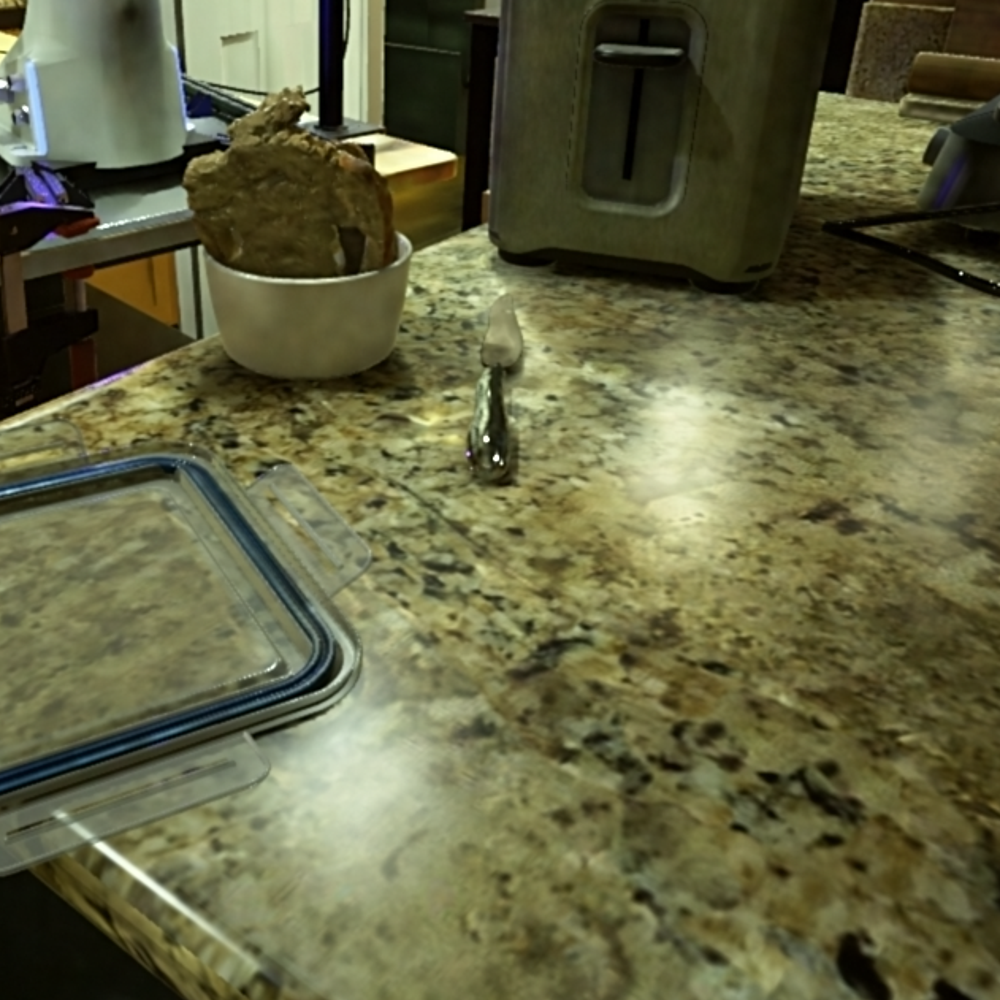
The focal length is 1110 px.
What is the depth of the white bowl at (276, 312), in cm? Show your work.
True size: about 9.6 cm
Edges: (215, 317), (405, 302)
Size in pixels = sqrt((405 - 215)^2 + (317 - 302)^2) = 191 px
Distance from the camera = focal length * true size / size in pixels = 1110 * 9.6 / 191 = 55.8 cm
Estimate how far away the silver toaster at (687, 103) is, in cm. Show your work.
True size: about 18.4 cm
Edges: (496, 92), (815, 111)
Size in pixels = sqrt((815 - 496)^2 + (111 - 92)^2) = 320 px
Distance from the camera = focal length * true size / size in pixels = 1110 * 18.4 / 320 = 63.8 cm
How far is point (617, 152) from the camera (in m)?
0.656
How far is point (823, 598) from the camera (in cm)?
40.1
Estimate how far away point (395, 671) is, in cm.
36.3
